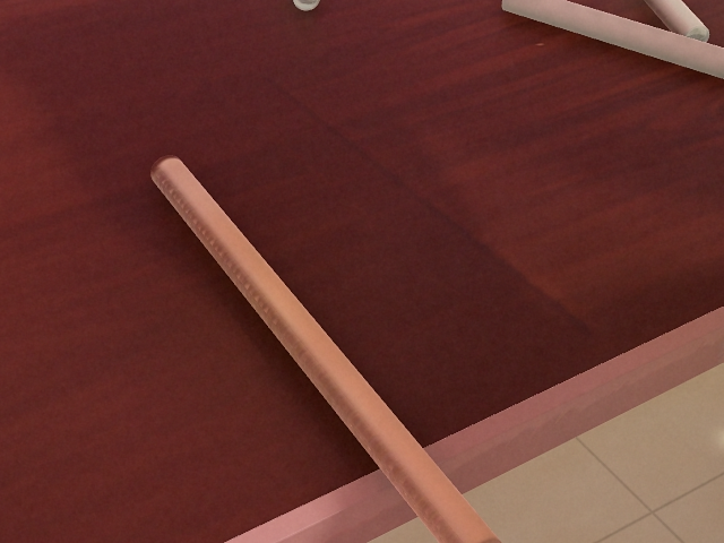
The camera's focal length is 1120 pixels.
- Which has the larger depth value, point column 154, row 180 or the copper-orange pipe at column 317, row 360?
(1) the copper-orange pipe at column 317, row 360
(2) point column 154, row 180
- 2
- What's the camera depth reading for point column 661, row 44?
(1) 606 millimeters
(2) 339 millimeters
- 1
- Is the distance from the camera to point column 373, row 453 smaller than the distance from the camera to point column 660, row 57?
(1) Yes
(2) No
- 1
